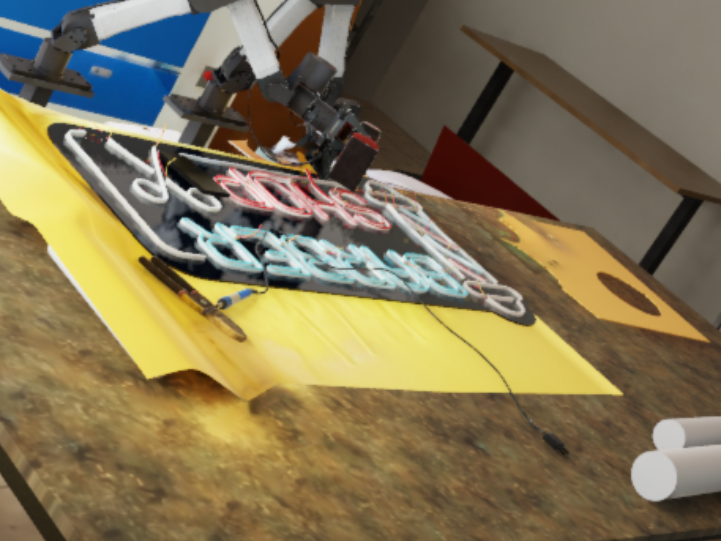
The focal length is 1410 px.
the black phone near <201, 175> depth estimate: 278 cm.
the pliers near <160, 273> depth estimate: 230 cm.
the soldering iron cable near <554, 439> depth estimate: 256 cm.
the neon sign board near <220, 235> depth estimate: 257 cm.
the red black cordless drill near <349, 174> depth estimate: 290 cm.
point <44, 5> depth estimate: 421 cm.
